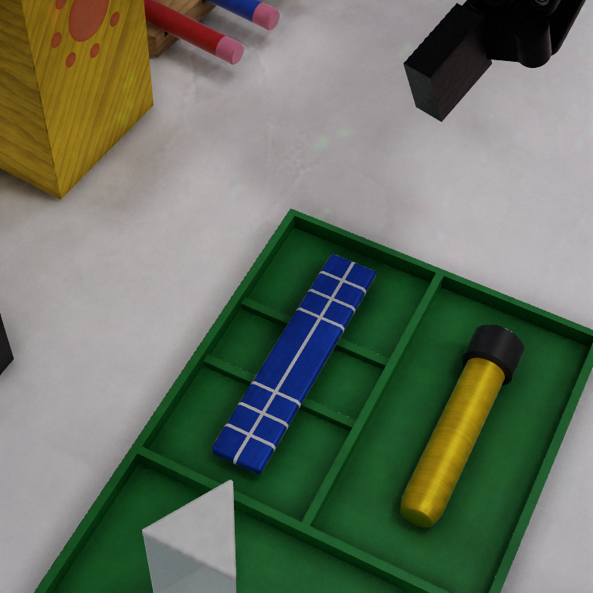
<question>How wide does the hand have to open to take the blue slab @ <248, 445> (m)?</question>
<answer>0.016 m.</answer>
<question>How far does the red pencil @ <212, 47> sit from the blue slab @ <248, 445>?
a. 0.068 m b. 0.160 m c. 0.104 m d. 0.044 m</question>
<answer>b</answer>
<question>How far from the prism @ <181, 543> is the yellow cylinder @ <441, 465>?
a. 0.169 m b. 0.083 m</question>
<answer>b</answer>
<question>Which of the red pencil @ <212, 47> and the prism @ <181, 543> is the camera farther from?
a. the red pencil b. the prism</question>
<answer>a</answer>
